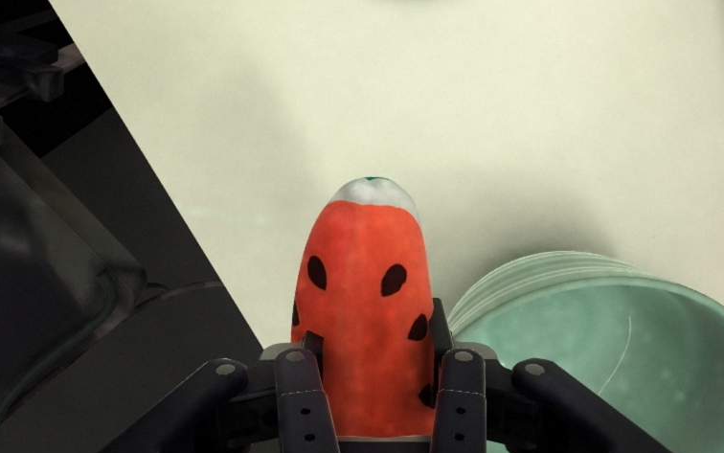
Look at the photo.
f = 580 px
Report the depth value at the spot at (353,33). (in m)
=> 0.279
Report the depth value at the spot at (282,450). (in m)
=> 0.124
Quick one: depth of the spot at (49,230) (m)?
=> 0.327
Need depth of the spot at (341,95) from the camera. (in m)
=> 0.293
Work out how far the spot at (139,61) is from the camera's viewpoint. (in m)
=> 0.286
